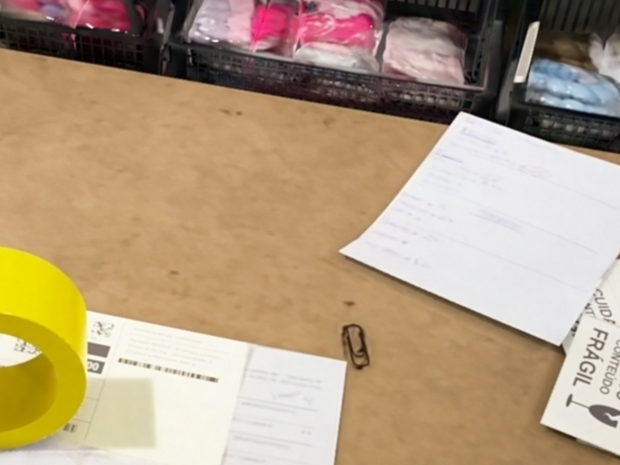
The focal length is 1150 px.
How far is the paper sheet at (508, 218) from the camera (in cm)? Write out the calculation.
Real size ≈ 15.0 cm
Endpoints: (411, 177), (612, 263)
Size in pixels = √((612 - 411)² + (263 - 177)²) = 219 px
Distance from the camera = focal length · real size / size in pixels = 1150 · 15.0 / 219 = 78.8 cm
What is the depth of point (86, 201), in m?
0.797
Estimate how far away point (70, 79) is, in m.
0.913
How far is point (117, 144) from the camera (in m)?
0.850
